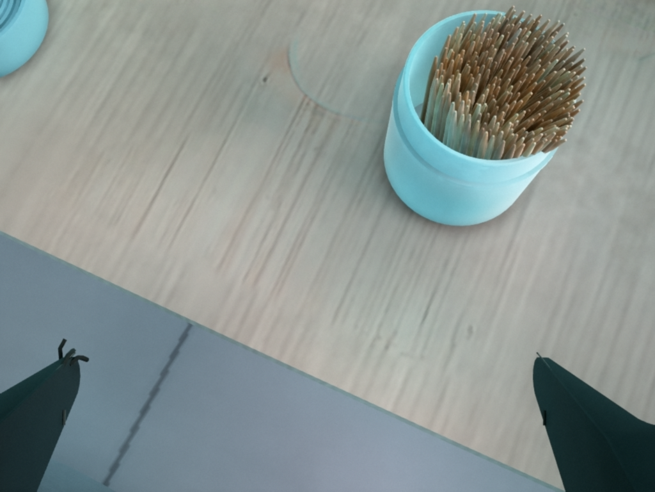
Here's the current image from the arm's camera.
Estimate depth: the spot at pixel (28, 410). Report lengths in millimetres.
106 mm
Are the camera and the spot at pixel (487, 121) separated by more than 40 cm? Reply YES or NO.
NO
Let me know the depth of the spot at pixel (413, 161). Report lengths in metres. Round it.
0.20 m
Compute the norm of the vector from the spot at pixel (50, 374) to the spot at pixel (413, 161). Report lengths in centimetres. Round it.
12 cm
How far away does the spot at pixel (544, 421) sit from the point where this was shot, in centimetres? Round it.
12 cm
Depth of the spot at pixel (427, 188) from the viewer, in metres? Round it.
0.21 m
